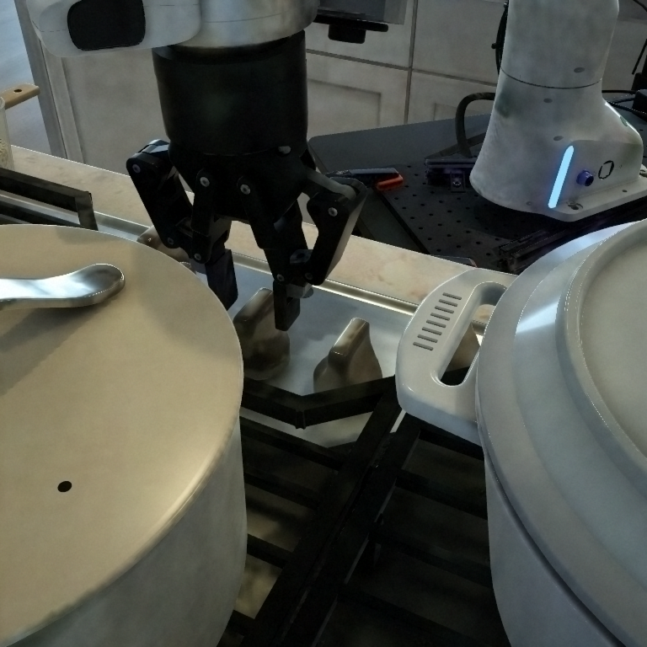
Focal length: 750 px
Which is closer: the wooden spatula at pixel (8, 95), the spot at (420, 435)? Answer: The spot at (420, 435)
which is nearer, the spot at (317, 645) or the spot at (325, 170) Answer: The spot at (317, 645)
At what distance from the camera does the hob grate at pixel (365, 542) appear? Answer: Approximately 34.5 cm
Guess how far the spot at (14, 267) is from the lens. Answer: Approximately 30.1 cm
